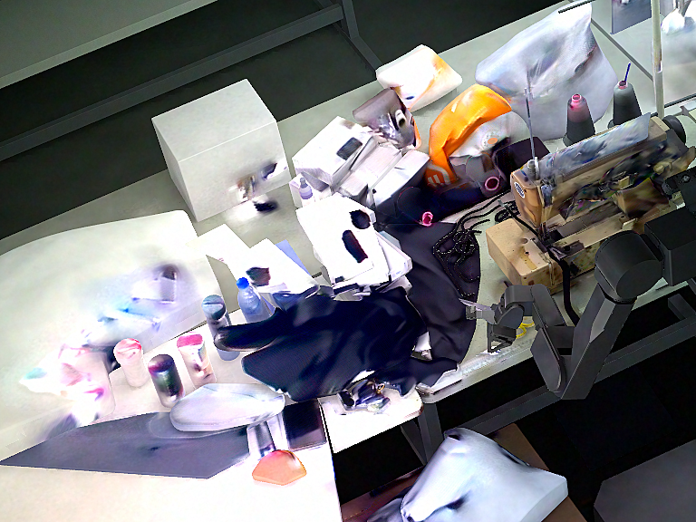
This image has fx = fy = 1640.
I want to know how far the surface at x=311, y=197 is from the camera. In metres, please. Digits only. 4.7
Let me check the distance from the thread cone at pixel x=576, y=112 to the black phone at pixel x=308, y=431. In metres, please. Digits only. 1.2
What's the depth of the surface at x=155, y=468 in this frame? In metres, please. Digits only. 4.2
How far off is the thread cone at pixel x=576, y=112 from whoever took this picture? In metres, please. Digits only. 4.5
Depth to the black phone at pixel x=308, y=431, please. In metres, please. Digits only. 4.2
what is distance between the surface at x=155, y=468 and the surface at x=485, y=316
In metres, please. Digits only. 0.9
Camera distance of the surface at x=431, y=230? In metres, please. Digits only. 4.6
